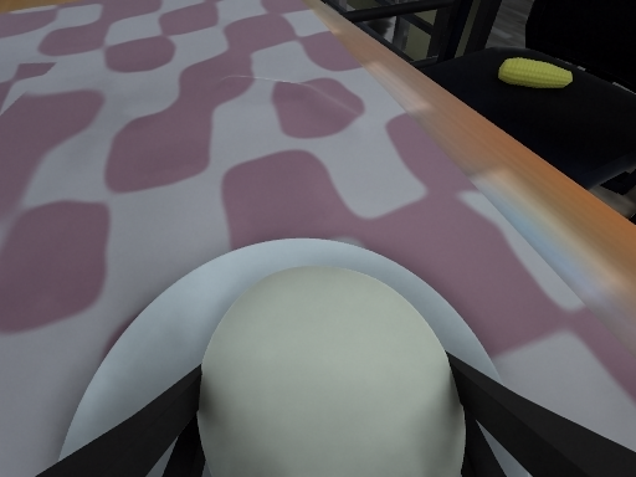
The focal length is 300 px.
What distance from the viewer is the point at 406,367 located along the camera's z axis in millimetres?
78

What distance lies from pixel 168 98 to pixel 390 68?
21.7cm

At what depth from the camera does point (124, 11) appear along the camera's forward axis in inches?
16.06

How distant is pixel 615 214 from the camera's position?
0.596ft

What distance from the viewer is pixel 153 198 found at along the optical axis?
19.5cm

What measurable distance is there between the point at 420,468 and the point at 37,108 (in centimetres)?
37.7

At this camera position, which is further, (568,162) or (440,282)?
(568,162)

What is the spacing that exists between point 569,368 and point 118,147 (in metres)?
0.31

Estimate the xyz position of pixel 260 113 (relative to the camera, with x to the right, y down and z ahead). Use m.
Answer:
(-0.049, -0.105, 0.249)

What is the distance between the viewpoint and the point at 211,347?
9.3 cm

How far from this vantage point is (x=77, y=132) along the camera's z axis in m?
0.24

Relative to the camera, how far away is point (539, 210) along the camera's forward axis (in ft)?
0.61

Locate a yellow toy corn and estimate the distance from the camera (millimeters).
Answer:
[526,67], 686 millimeters

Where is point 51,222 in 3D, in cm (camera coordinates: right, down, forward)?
(-16.6, -1.0, 18.5)

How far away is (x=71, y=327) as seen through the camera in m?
0.14

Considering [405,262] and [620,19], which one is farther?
[620,19]

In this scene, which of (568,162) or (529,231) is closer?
(529,231)

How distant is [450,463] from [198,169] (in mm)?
211
